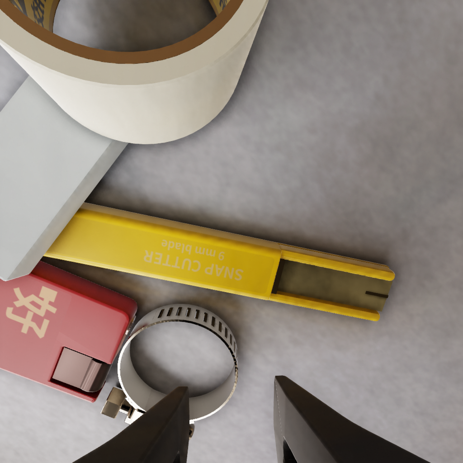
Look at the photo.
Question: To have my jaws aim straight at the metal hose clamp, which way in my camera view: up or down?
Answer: Down.

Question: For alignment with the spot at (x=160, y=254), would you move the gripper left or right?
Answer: Left.

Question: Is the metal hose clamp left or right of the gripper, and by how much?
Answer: Left by 10 millimeters.

